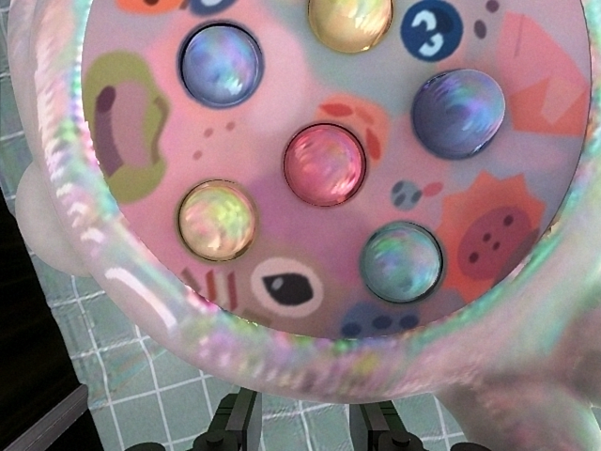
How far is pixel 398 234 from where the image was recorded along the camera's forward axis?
10.7 cm

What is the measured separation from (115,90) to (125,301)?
6.1 centimetres

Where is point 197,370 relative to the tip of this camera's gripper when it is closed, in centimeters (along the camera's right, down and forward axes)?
(-8.9, 5.3, 18.7)

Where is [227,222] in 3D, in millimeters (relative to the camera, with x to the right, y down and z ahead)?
(-19, -1, 103)

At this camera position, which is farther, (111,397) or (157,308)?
(111,397)

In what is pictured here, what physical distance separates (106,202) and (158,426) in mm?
300

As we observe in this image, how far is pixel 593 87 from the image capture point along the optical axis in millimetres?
107

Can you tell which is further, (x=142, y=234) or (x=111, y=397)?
(x=111, y=397)

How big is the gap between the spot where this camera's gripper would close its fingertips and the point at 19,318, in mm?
567

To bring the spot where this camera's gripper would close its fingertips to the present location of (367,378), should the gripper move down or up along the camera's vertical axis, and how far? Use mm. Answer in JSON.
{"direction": "up", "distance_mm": 26}

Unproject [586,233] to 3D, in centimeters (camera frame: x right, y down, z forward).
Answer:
(7.9, 0.2, 11.0)

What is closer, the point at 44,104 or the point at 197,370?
the point at 44,104

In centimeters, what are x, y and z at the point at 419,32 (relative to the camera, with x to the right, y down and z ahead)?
(3.2, -5.2, 10.8)

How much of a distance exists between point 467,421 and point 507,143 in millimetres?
87

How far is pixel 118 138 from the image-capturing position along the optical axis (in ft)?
0.364

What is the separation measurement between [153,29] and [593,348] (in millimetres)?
153

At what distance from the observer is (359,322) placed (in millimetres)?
112

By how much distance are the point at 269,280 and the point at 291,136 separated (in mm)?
41

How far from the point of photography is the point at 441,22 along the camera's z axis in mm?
107

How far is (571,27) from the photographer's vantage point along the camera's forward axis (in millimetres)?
107

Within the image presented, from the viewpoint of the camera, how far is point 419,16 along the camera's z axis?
0.352 feet

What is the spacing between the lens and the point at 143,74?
11.0cm

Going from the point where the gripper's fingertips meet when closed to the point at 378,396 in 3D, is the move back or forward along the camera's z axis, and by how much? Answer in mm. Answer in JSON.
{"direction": "back", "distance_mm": 28}

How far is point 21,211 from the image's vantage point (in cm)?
13.7

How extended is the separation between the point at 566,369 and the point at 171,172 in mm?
129
